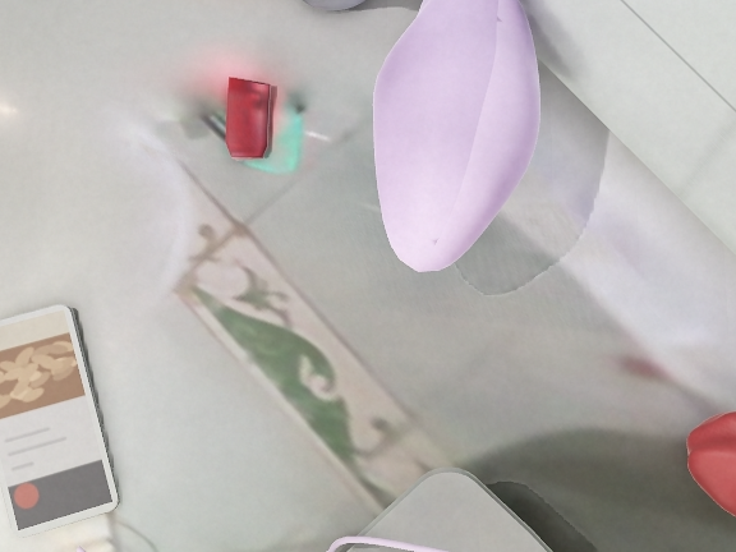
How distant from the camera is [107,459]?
102.7 centimetres

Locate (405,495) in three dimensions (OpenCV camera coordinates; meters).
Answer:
(0.026, 0.150, 0.942)

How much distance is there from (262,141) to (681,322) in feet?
1.14

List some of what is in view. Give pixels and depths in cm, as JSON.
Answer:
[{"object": "mobile phone", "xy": [23, 387], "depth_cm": 103.8}]

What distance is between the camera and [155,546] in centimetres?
101.9

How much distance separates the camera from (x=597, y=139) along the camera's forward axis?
1.06 meters

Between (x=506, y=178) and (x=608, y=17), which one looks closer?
(x=608, y=17)

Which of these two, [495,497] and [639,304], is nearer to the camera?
[495,497]

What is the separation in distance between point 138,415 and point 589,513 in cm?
34.5

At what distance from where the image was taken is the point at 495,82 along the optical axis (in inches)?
36.92

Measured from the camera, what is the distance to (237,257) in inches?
41.64

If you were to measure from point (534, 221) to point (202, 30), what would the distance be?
11.99 inches

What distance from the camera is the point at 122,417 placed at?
3.405ft

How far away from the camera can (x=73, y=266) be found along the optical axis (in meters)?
1.06

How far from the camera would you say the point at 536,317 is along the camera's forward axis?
1.04m

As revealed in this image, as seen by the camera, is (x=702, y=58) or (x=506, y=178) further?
(x=506, y=178)

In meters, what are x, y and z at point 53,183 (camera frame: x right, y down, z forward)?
(-0.247, -0.073, 1.074)

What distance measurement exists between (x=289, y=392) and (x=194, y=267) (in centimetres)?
12.2
